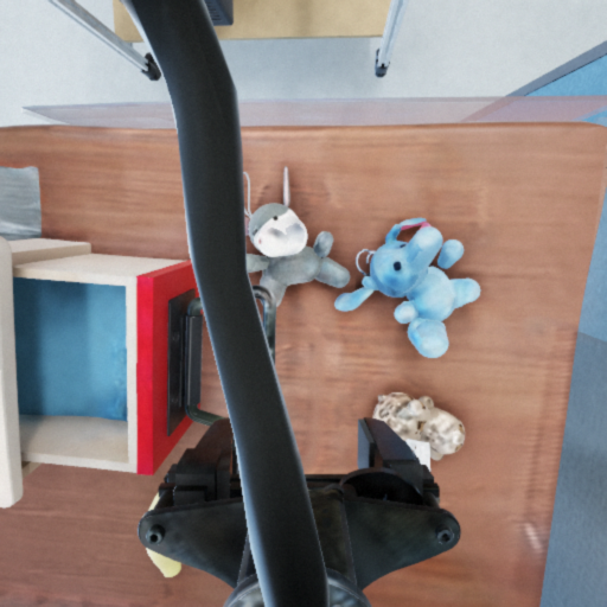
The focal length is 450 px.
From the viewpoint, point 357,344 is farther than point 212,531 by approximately 18.0 cm.
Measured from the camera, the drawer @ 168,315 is 25.9 cm away.
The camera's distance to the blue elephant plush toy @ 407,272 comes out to 27.3 cm.
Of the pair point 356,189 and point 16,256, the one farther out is point 356,189.
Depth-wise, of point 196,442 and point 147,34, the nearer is point 147,34.
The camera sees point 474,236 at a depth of 30.1 cm.
